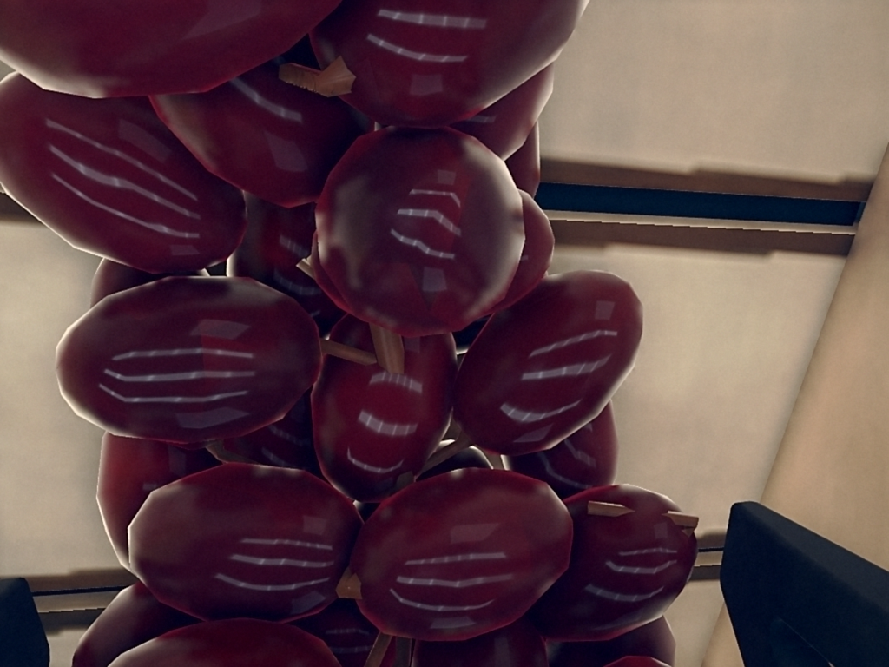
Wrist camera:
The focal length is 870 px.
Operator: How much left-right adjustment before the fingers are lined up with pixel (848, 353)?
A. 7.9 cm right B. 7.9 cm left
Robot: A
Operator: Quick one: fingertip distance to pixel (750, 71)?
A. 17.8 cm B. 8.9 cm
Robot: B
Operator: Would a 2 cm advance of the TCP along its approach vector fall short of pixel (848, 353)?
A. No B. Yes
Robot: B
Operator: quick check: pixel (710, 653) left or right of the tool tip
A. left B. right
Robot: B
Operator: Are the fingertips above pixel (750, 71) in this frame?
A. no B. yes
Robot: A
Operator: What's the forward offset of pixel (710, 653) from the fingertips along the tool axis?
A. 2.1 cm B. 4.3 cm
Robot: B
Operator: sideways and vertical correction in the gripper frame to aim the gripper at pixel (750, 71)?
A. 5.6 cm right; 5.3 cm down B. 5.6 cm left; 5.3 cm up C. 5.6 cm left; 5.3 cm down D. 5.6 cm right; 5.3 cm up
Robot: D
